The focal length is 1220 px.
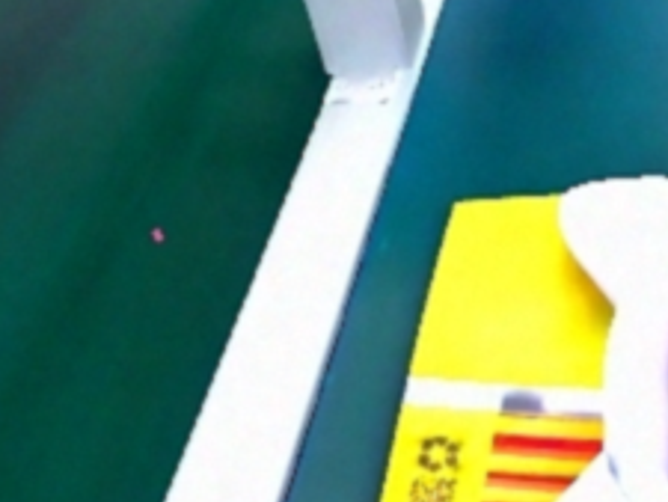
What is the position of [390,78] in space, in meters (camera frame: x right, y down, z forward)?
(0.026, -0.078, 0.549)

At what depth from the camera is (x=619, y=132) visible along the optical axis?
49.6 centimetres

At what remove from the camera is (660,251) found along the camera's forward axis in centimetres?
39.4

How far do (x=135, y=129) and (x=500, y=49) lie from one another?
0.175 metres

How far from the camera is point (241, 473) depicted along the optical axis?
1.367ft

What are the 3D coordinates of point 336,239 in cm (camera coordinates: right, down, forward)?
(0.1, -0.5, 48.7)

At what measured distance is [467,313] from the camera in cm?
44.0

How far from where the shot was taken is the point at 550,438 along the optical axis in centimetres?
39.5

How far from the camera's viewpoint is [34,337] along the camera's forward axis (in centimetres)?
49.4

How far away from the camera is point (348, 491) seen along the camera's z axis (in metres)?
0.403

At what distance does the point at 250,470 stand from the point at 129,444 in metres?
0.053

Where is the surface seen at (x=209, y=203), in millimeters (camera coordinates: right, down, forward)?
(-53, -21, 529)

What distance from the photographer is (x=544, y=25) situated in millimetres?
559

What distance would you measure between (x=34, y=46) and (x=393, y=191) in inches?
9.97

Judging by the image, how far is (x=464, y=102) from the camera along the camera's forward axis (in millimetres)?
532
